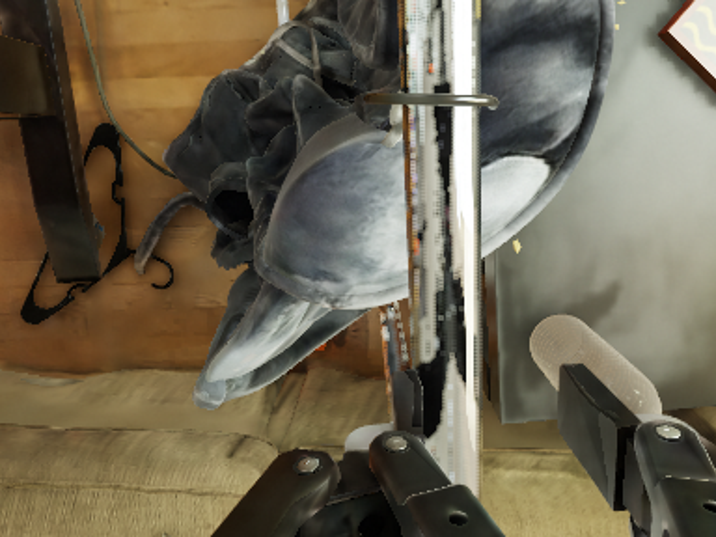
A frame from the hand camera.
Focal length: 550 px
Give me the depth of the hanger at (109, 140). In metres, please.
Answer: 0.977m or so.
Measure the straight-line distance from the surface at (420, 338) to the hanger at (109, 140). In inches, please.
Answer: About 38.3in, straight-line.
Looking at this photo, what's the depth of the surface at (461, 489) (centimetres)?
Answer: Maybe 9.4cm.
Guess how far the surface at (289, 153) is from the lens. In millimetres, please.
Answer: That's 779mm.
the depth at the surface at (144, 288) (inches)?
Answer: The surface at (144, 288) sits about 41.0in away.
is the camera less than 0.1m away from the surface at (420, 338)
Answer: no
